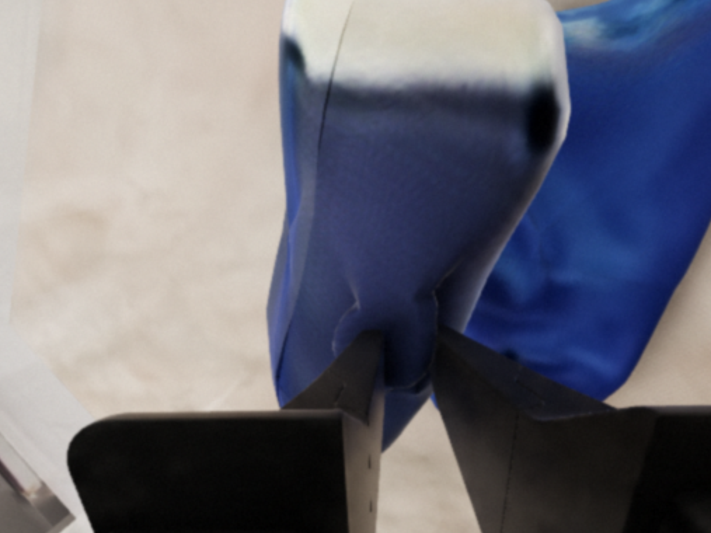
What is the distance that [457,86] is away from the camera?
75 mm

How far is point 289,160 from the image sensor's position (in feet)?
0.385

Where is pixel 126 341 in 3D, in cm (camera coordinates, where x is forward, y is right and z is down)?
(45.9, -29.9, 9.9)

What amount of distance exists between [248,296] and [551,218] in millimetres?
260

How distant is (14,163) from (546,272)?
1627 mm

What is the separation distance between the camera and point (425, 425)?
310 millimetres

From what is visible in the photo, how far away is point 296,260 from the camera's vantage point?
4.90 inches

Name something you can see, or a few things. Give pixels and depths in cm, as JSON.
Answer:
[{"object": "navy folded cloth", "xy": [386, 51], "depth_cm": 7.7}]

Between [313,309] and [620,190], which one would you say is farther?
[620,190]

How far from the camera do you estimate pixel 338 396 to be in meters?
0.062

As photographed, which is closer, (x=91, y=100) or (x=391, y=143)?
(x=391, y=143)

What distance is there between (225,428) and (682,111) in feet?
0.681

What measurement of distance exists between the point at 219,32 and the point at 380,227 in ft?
0.871

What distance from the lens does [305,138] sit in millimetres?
101

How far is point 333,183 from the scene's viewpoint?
0.314ft

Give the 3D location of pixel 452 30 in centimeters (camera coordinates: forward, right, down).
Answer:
(7.2, 1.8, -4.4)

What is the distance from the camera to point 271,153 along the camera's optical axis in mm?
288
